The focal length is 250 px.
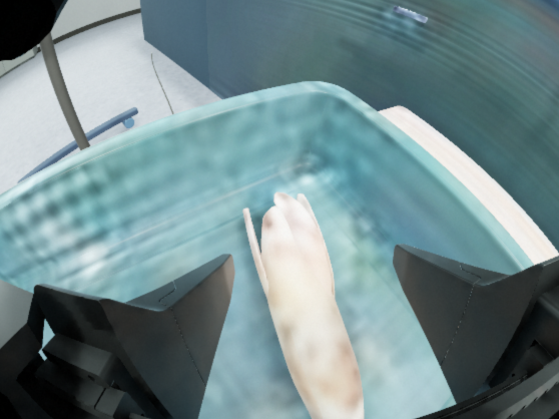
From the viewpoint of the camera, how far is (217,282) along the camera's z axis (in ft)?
0.287

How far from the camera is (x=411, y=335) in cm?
12.7

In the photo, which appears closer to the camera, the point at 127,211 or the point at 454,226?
the point at 454,226

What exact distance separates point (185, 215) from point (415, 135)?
0.271 meters

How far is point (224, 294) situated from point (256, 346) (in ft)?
0.169

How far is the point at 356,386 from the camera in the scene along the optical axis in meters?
0.088

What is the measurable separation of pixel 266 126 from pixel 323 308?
0.393ft

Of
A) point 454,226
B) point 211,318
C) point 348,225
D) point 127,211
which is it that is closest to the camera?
point 211,318

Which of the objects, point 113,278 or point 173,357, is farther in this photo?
point 113,278

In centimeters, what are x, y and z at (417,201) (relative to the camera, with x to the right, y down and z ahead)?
(8.4, -0.4, 13.7)

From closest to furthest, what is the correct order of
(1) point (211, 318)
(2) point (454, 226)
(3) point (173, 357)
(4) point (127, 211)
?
1. (3) point (173, 357)
2. (1) point (211, 318)
3. (2) point (454, 226)
4. (4) point (127, 211)

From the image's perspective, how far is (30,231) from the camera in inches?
4.07

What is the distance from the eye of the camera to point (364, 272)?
0.502ft

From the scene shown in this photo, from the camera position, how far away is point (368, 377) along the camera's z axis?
0.370 feet

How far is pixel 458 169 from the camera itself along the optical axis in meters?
0.238

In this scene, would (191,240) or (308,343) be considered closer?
(308,343)

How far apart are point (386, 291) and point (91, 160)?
191 mm

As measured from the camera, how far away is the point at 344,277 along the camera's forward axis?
15.1 centimetres

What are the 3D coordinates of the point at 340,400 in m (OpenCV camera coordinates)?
(0.024, 0.083, 0.084)

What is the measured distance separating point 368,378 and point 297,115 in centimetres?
17.8

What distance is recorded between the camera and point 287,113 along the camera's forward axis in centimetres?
16.6

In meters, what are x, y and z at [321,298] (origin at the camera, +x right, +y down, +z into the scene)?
(0.019, 0.042, 0.113)
